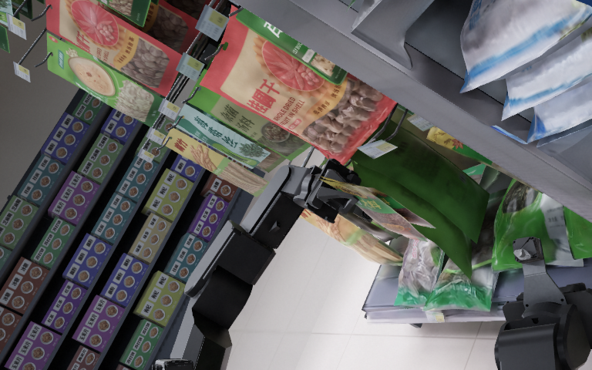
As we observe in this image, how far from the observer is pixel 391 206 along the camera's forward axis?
114.4cm

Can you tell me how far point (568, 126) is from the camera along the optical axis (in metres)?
0.705

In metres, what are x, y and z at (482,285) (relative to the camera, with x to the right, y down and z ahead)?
(0.380, 0.204, 1.423)

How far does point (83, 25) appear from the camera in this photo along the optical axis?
55.22 inches

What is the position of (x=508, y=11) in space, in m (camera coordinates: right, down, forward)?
(0.196, -0.161, 0.647)

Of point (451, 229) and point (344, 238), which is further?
point (344, 238)

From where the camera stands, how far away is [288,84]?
1.237 metres

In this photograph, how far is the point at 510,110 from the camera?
73.1 cm

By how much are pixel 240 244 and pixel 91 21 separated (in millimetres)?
530

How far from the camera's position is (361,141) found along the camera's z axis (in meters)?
1.314

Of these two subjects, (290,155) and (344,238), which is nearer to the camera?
(290,155)

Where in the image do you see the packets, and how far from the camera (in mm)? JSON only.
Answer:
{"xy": [190, 153], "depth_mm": 1857}

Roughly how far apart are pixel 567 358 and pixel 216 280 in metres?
0.773

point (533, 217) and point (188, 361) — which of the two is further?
point (533, 217)

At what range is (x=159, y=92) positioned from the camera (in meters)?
1.596

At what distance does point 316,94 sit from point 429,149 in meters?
0.393

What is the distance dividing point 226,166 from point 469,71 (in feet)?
3.798

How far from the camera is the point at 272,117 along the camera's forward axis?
1318 millimetres
